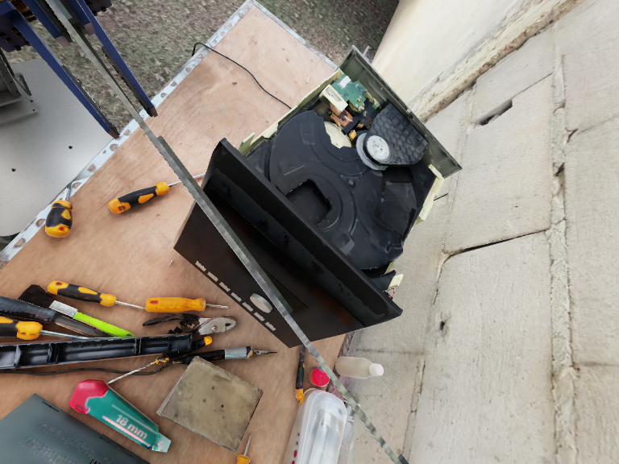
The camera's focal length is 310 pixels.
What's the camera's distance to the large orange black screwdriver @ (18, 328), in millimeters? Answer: 420 millimetres
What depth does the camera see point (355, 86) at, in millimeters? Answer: 487 millimetres
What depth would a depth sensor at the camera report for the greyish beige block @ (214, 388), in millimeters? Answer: 462 millimetres
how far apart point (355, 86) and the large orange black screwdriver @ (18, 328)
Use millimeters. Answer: 596 millimetres
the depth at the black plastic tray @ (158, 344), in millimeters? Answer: 492 millimetres
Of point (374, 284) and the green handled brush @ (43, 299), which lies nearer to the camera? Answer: point (374, 284)
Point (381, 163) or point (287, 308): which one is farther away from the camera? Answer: point (381, 163)
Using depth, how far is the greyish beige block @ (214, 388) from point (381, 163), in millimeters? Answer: 417 millimetres
